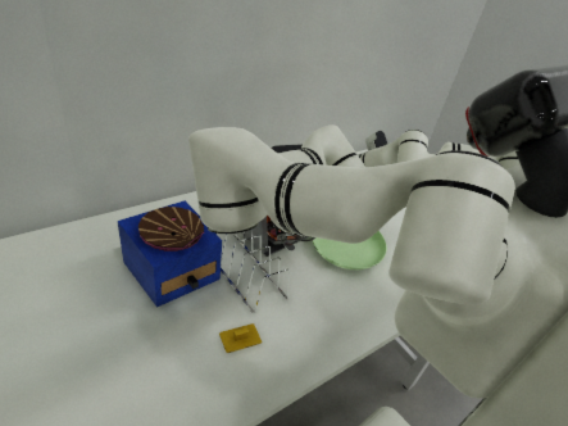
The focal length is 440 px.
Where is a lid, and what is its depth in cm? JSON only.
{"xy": [250, 334], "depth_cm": 86.6}
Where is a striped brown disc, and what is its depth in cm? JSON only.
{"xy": [158, 214], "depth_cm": 85.8}
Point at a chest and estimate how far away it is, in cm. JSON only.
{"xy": [151, 267], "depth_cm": 79.0}
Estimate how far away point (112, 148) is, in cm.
91.9
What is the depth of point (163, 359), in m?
0.791
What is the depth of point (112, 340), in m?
0.793
